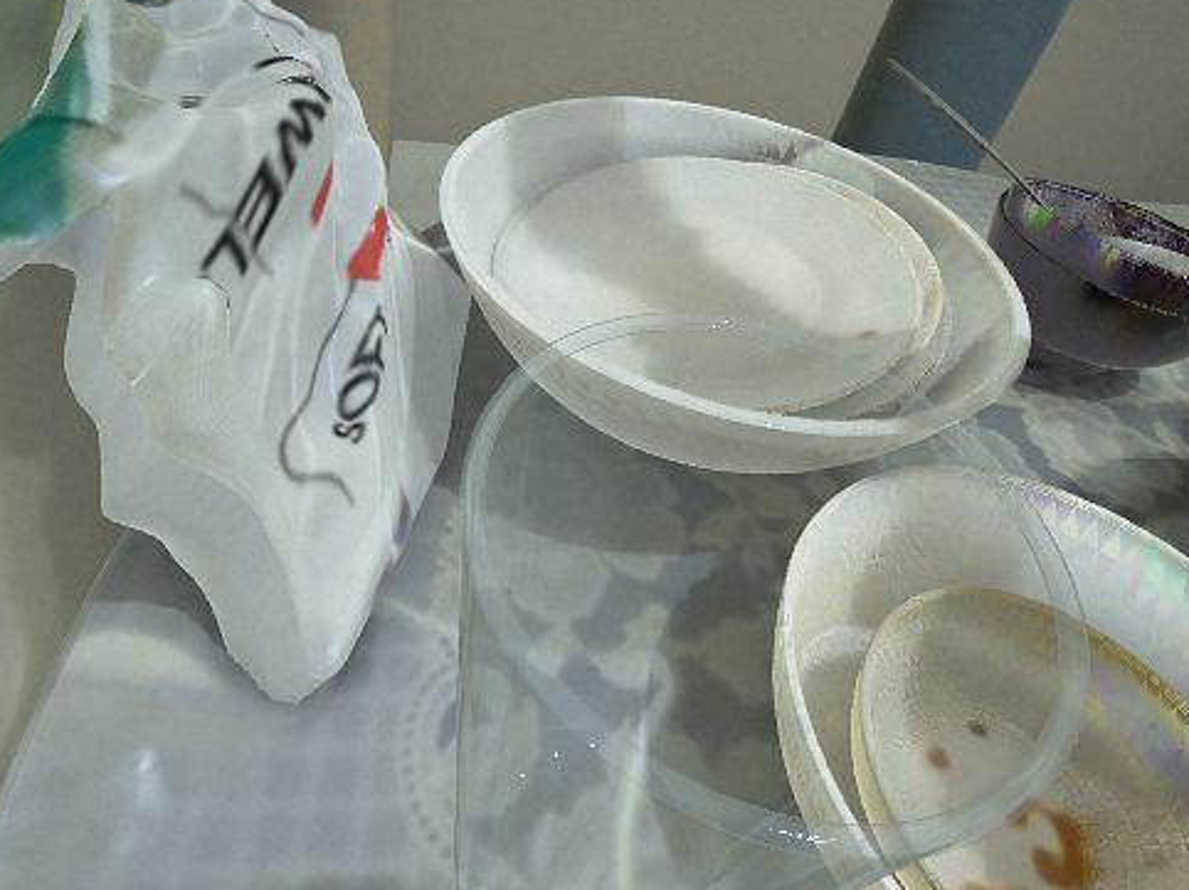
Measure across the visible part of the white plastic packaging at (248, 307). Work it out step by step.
True size ≈ 14.2 cm
Edge pixels: (44, 80), (422, 500)
Apparent size = sqrt((422 - 44)^2 + (500 - 80)^2) = 565 px
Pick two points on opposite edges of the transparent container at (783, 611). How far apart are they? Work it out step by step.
True size ≈ 6.9 cm
Edge pixels: (461, 611), (1082, 611)
Apparent size = 1082 - 461 = 621 px
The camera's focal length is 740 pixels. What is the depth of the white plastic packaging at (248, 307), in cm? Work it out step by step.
Depth = focal length * true size / apparent size = 740 * 14.2 / 565 = 18.6 cm
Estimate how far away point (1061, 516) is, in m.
0.21
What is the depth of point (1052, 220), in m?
0.32
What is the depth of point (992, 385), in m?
0.21
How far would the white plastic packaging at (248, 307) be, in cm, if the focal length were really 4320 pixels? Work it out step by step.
Depth = focal length * true size / apparent size = 4320 * 14.2 / 565 = 108.6 cm
